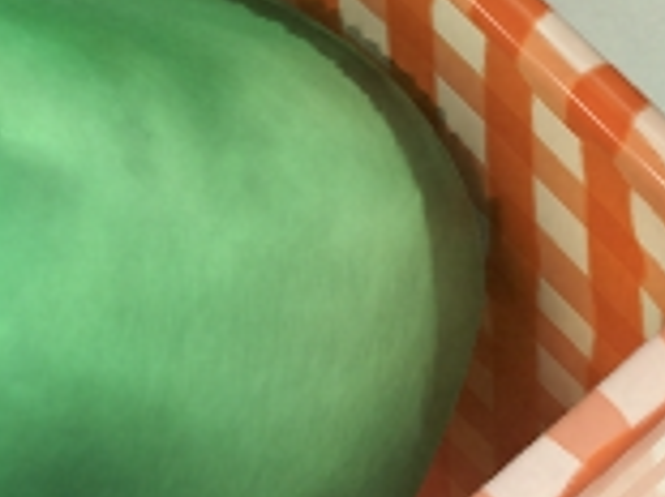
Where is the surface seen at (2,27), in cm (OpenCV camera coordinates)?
(-2.2, -1.5, 55.6)

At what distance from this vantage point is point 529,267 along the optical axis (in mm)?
584

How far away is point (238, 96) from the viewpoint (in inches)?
22.20

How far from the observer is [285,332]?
1.842 feet

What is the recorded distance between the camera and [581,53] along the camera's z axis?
56.3 cm

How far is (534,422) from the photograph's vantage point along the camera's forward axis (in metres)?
0.601

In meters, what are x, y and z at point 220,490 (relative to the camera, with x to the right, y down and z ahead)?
(-0.008, 0.016, 0.562)

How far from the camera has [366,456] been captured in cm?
57.3

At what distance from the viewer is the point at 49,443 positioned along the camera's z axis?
0.552m

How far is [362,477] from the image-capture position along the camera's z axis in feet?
1.881

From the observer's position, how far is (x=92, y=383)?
0.551 metres

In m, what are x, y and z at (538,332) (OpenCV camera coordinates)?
(0.015, 0.006, 0.590)
